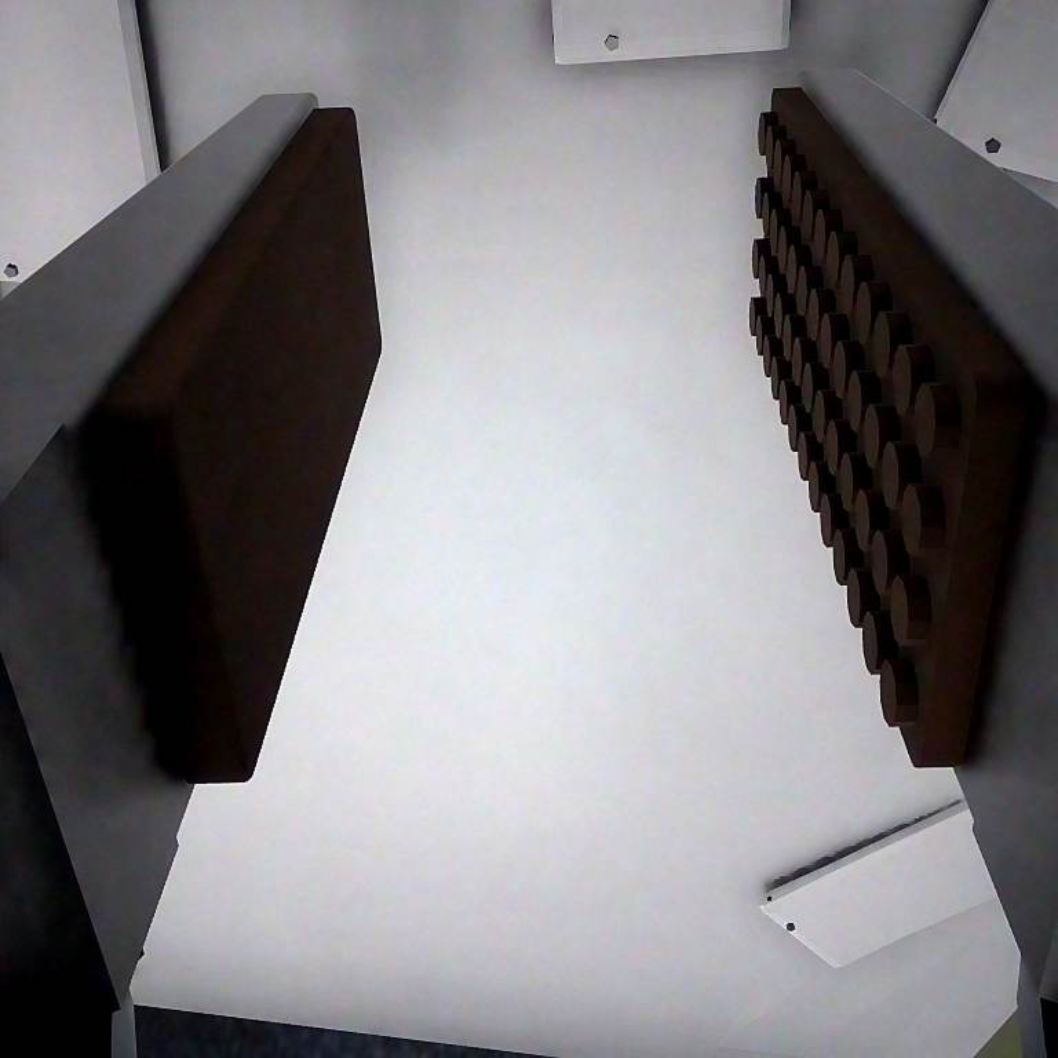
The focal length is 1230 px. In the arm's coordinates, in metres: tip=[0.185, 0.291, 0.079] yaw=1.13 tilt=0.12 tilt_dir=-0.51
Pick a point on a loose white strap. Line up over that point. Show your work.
Loose white strap: pixel (923, 865)
Spot straight below the gripper: (560, 93)
Gap right in the picture ≈ 0.052 m
Gap up in the picture ≈ -0.120 m
Picture right, in the arm's axes = (cos(yaw), sin(yaw)) = (cos(1.13), sin(1.13)) = (0.427, 0.904)
Picture up, in the arm's axes = (-sin(yaw), cos(yaw)) = (-0.904, 0.427)
Move = gap right · picture right + gap up · picture up = 0.052 · (0.427, 0.904) + (-0.120) · (-0.904, 0.427) = (0.131, -0.004) m
Goal = tip + move = (0.185, 0.291) + (0.131, -0.004) = (0.316, 0.287) m
Length of the move = √(0.131² + (-0.004)²) = 0.131 m
Lined up to begin with (within 0.02 m)? 0.131 ≥ 0.02, so no
